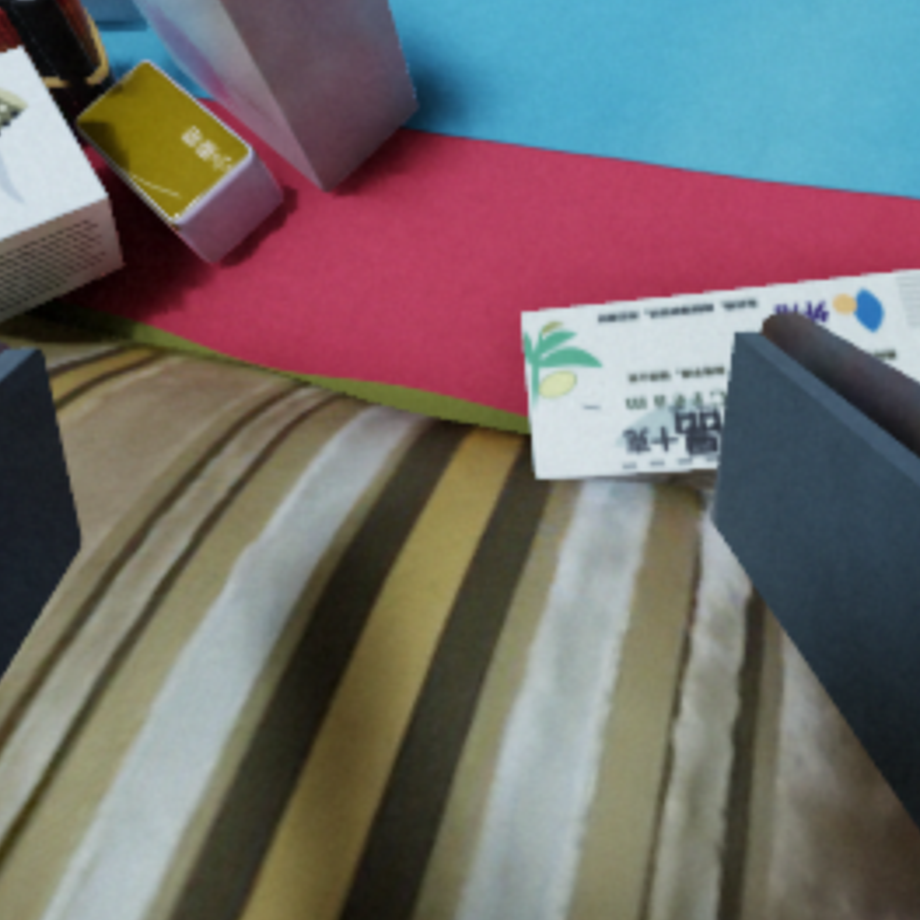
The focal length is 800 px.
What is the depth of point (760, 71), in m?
0.184
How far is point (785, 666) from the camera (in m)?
0.114
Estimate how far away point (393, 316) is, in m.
0.186
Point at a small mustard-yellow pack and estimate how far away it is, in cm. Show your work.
Pixel: (211, 159)
Edge pixels: (112, 87), (254, 230)
Size in pixels = √((254 − 112)² + (230 − 87)²) = 202 px
True size ≈ 5.0 cm
Depth = focal length × true size ÷ size in pixels = 800 × 5.0 ÷ 202 = 19.8 cm
